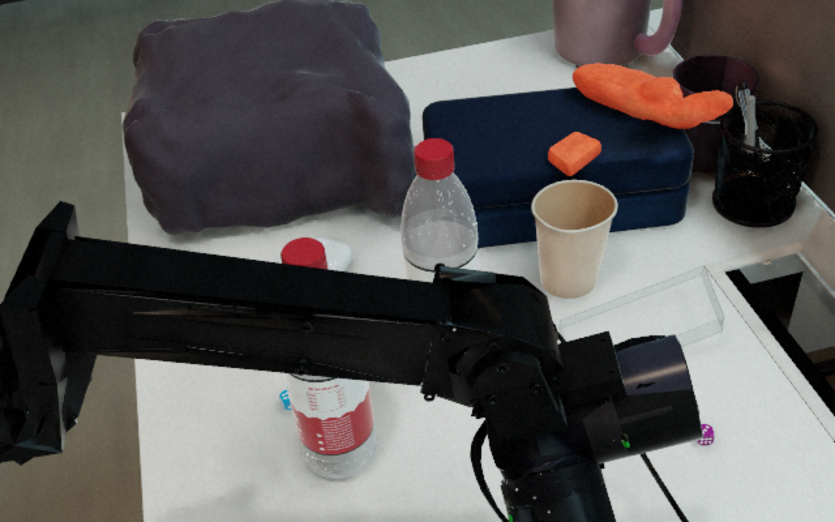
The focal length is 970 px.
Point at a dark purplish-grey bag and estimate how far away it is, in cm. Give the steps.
Position in the image: (231, 131)
Endpoints: (122, 126), (409, 103)
Size in pixels = √((409 - 122)² + (126 - 103)²) = 288 px
Physical size ≈ 28.0 cm
Distance from the camera = focal length · physical size / size in pixels = 970 · 28.0 / 288 = 94.3 cm
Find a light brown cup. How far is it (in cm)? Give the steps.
Position in the image: (574, 262)
Endpoints: (574, 180), (574, 298)
Size in pixels = 298 - 180 = 118 px
Physical size ≈ 11.3 cm
Distance from the camera = focal length · physical size / size in pixels = 970 · 11.3 / 118 = 92.9 cm
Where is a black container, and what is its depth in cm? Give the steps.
Position in the image: (748, 209)
Endpoints: (739, 224), (777, 101)
Size in pixels = √((777 - 739)² + (224 - 101)²) = 129 px
Physical size ≈ 12.9 cm
Distance from the camera = focal length · physical size / size in pixels = 970 · 12.9 / 129 = 97.0 cm
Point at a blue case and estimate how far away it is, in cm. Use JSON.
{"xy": [659, 213], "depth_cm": 97.9}
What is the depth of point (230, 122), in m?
0.94
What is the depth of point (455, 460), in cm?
79.2
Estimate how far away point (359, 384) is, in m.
0.72
